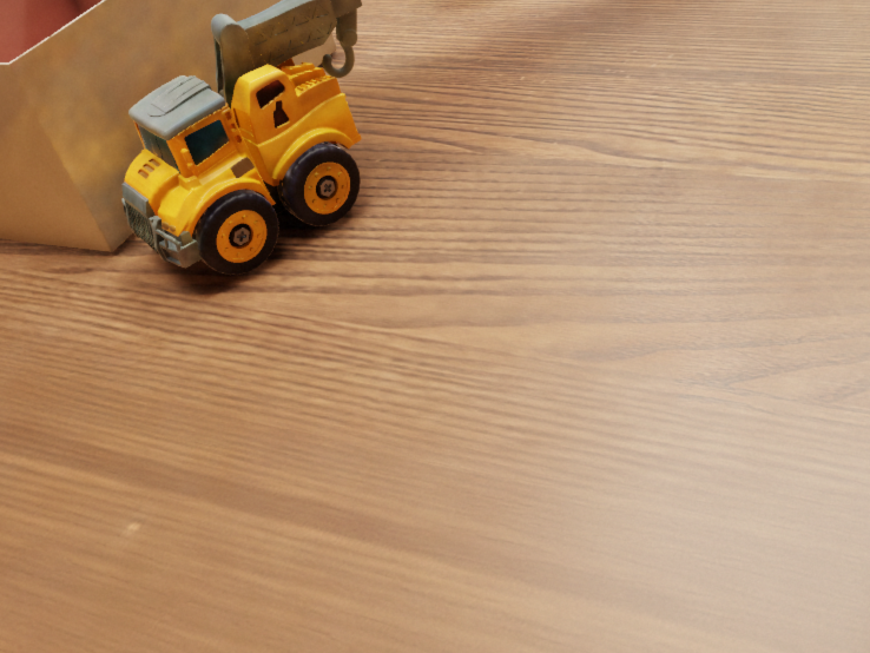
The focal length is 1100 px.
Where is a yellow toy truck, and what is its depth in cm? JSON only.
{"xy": [272, 143], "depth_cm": 44.3}
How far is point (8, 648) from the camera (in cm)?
32.5
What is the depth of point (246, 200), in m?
0.44
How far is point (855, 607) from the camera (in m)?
0.28
